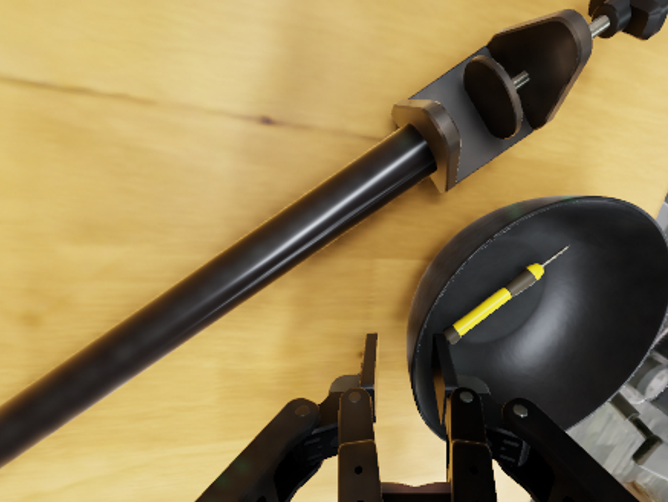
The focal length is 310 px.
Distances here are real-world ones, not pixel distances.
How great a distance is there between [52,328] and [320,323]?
14.6 cm

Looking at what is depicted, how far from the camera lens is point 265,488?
0.325 ft

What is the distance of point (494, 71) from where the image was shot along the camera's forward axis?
0.123 meters

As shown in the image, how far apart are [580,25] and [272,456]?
18.5 cm

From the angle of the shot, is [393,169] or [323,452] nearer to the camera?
[323,452]

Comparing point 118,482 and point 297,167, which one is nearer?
point 297,167

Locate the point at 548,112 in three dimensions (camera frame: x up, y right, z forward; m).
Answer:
(0.069, 0.108, 0.135)

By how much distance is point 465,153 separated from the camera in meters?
0.160

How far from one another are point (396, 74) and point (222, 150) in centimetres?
10.1

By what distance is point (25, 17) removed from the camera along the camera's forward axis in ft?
0.509

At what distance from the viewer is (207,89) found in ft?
0.541

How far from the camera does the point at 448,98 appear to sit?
0.158 m

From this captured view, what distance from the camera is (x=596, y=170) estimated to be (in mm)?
185

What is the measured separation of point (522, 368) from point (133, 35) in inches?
12.09

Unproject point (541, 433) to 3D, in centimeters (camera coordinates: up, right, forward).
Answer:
(-6.1, 7.0, 8.9)

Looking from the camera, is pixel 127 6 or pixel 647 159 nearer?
pixel 127 6

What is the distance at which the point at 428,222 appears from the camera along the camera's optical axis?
0.194 meters
